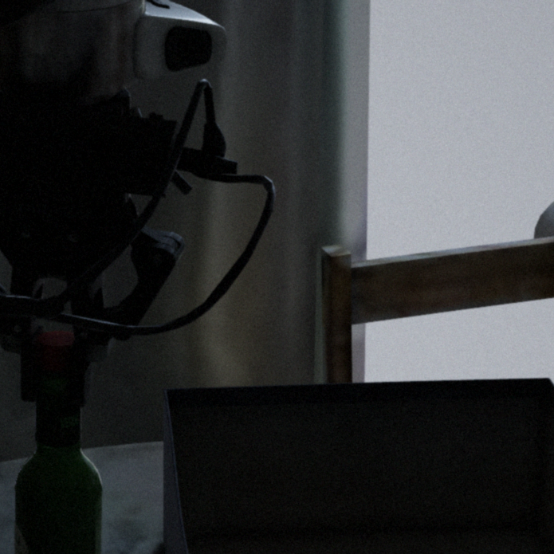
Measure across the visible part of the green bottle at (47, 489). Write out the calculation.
True size ≈ 4.8 cm
Opposite edges: (14, 489), (101, 489)
Apparent size = 101 - 14 = 87 px
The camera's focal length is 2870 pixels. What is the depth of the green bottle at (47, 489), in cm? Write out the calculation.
Distance = focal length * true size / apparent size = 2870 * 4.8 / 87 = 158.3 cm
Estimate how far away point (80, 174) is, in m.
1.40
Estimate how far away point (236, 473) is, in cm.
197.9
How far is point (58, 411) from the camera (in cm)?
154.5
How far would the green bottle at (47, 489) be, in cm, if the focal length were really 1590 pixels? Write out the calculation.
Distance = focal length * true size / apparent size = 1590 * 4.8 / 87 = 87.7 cm
